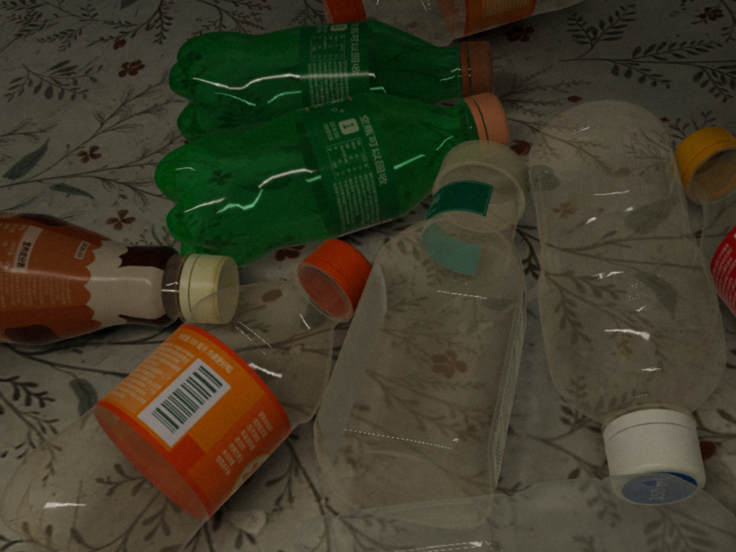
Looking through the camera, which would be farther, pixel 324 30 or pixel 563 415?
pixel 324 30

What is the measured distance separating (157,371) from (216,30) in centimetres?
31.9

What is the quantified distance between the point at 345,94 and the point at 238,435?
190mm

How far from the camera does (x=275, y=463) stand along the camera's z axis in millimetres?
343

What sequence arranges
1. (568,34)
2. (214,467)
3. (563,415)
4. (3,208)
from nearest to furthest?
(214,467) < (563,415) < (3,208) < (568,34)

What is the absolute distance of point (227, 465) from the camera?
0.30 m

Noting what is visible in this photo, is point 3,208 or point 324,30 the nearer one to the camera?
point 324,30

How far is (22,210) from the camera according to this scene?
46.7 cm

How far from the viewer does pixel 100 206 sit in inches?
18.12

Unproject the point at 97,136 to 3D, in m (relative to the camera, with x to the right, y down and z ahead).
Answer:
(-0.155, -0.080, 0.501)

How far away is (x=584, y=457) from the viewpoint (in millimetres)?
326

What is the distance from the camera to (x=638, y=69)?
47.4 cm

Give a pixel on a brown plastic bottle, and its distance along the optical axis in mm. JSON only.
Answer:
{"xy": [96, 282], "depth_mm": 363}

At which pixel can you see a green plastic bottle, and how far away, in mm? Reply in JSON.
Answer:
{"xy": [361, 171], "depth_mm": 378}

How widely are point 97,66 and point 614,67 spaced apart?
0.31m

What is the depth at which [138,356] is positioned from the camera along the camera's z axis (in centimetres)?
38.9

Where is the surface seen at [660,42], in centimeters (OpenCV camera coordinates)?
(16.3, -13.1, 48.7)

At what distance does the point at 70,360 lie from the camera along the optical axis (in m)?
0.39

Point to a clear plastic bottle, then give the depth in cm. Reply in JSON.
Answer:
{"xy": [120, 471], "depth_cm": 28.0}

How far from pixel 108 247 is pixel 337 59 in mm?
141
